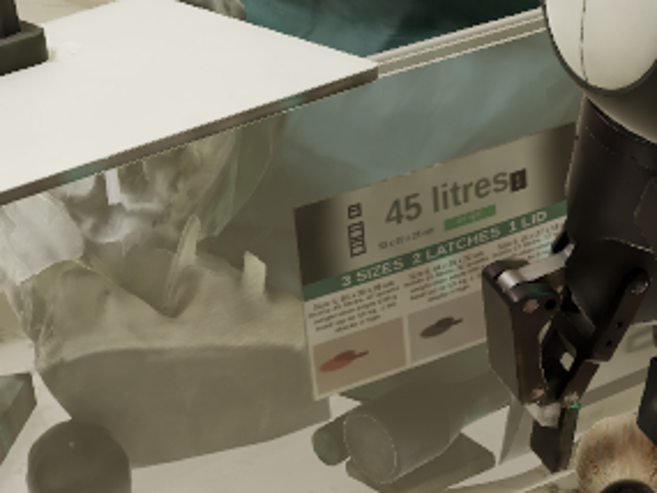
Depth of the flat white board near 180,67 from the viewer (centimeters)?

96.4cm.

Find the depth of pixel 485,208. Give it in centimeters.

103.3cm.

Need depth of pixel 395,358 from the camera. Give it in centimeters.

103.9cm.

